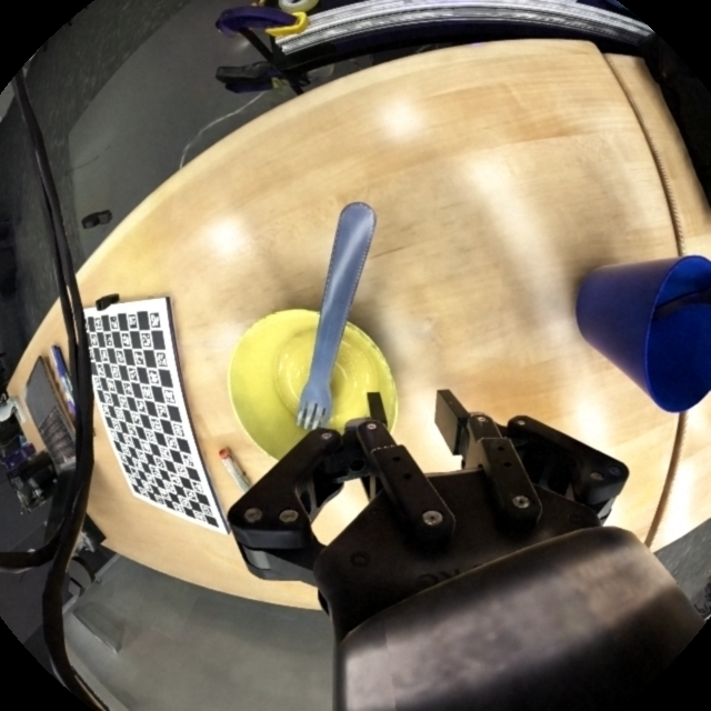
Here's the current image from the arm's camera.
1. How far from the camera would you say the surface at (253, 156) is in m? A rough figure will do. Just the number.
0.19
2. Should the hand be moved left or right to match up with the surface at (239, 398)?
left
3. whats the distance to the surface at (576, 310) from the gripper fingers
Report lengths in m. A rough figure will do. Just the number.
0.14
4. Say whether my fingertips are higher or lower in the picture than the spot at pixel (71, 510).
higher
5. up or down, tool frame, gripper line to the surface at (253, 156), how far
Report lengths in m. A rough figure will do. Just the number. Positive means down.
-0.17
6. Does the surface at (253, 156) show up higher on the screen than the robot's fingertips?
yes
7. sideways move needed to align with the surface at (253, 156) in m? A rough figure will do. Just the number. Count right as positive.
-0.11
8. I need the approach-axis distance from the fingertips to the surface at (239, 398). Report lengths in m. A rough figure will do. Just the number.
0.04
